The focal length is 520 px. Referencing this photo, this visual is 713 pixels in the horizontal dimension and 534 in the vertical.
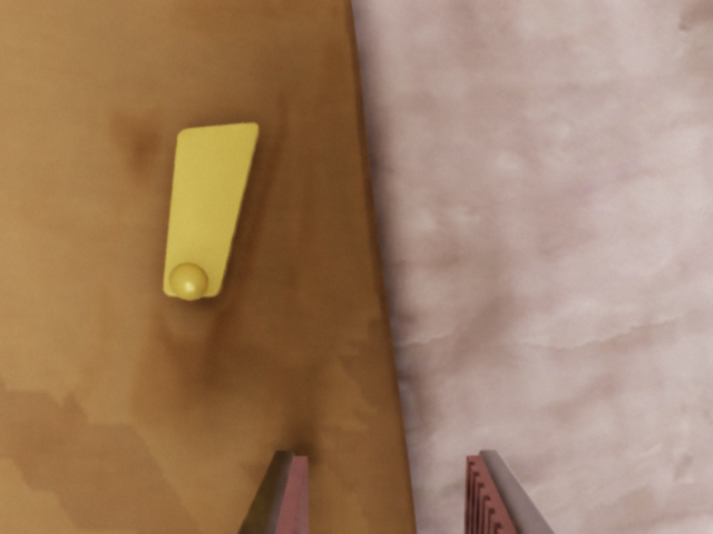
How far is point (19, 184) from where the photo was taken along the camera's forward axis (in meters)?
0.128

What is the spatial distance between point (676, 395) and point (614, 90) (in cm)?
9.1

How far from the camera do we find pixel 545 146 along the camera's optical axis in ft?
0.499

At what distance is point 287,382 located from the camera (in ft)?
0.441

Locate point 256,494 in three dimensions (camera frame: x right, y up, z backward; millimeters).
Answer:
(-18, -42, -96)

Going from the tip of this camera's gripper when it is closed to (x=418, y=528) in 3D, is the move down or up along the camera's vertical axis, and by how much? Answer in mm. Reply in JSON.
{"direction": "down", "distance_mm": 23}

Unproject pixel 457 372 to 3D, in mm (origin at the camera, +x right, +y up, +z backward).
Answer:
(29, -30, -147)

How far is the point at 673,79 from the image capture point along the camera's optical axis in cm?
15.5

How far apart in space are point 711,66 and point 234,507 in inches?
7.27

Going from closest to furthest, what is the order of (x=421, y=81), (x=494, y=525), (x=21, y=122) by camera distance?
(x=494, y=525) → (x=21, y=122) → (x=421, y=81)

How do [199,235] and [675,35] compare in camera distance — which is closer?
[199,235]

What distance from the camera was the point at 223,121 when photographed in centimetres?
13.8

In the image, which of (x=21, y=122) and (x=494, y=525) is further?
(x=21, y=122)

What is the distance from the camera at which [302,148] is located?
14.1 centimetres

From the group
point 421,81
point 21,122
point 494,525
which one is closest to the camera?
point 494,525

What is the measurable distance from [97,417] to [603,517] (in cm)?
14.0

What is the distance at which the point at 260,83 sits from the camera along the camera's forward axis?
14.1 centimetres

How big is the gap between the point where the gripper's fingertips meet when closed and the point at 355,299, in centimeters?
4.9

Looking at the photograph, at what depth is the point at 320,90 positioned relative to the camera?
14.3 centimetres

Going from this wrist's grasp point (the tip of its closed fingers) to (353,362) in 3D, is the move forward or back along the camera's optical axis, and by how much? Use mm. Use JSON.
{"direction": "forward", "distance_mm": 24}

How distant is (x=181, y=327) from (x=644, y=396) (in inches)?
5.15

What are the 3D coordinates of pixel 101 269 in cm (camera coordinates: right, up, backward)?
(-6.5, -0.1, -13.2)

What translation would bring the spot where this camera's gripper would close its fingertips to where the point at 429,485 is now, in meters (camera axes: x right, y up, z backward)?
(0.014, -0.011, -0.033)

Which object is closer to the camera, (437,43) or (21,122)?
(21,122)

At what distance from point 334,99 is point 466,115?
3.9cm

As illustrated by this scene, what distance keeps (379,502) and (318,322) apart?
0.049 m

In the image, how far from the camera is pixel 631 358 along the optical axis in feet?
0.491
